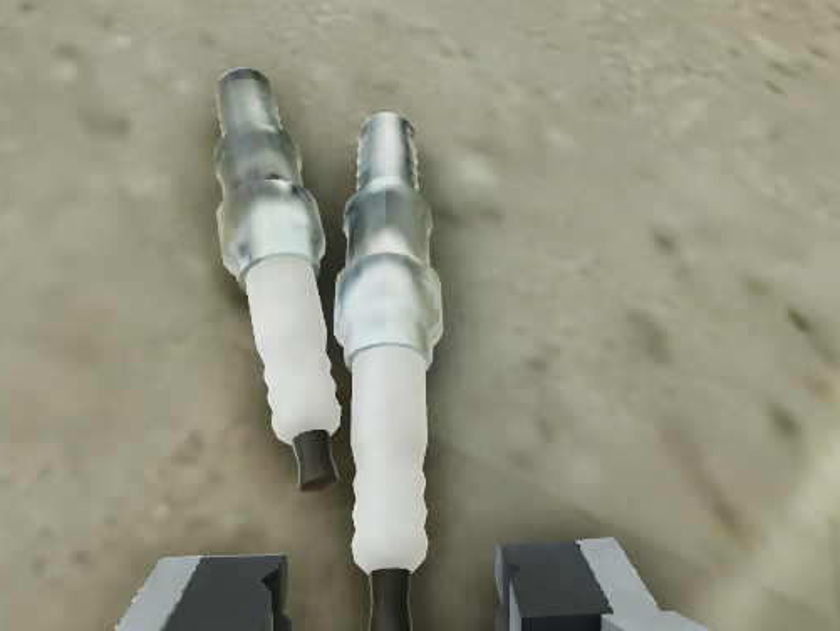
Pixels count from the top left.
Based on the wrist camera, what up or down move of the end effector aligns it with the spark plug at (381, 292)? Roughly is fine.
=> up by 4cm
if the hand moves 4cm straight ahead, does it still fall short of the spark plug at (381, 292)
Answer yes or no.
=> no
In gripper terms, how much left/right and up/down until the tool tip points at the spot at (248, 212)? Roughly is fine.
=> left by 2cm and up by 5cm
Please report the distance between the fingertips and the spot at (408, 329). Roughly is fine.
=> 4cm
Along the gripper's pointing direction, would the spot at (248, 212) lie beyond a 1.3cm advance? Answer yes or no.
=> yes
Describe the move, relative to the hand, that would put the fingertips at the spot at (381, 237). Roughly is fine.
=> left by 0cm, up by 4cm and forward by 3cm
